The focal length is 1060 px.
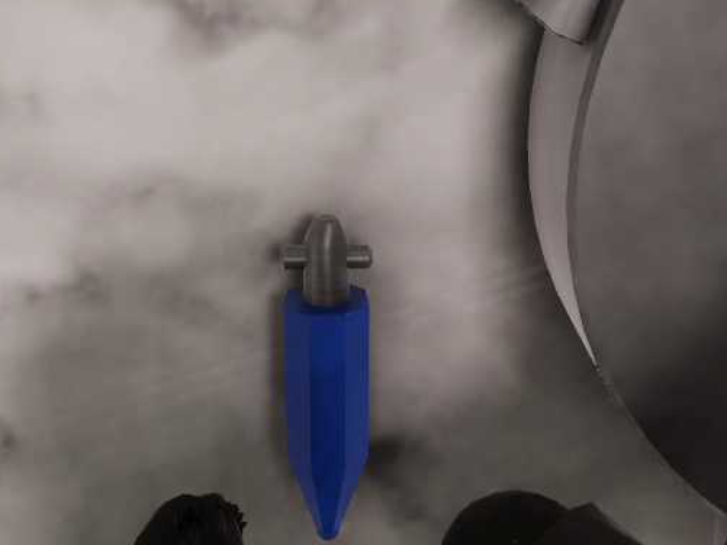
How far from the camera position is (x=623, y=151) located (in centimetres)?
13.4

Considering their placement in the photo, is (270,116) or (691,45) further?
(270,116)

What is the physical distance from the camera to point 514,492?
0.480 feet

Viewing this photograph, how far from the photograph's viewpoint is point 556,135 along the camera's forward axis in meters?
0.142

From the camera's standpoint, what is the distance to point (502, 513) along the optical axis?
0.141 meters

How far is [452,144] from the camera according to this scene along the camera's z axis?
0.162 metres

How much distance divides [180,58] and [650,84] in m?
0.067

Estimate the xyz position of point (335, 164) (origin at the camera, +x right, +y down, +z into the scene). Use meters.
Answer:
(-0.004, -0.017, 0.163)

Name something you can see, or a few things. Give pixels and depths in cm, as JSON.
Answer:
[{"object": "blue spike", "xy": [331, 303], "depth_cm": 16.0}]

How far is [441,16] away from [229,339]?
0.062 meters

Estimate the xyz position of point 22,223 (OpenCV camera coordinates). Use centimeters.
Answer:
(-5.4, -0.8, 16.4)

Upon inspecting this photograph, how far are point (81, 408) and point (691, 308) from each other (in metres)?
0.099

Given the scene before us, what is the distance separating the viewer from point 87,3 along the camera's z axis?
151 mm

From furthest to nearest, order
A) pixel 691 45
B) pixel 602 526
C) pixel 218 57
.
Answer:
pixel 218 57, pixel 691 45, pixel 602 526

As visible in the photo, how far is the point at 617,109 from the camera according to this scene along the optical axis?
5.20 inches

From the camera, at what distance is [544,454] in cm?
18.5

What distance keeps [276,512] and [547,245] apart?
6.9 centimetres

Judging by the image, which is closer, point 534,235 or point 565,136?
point 565,136
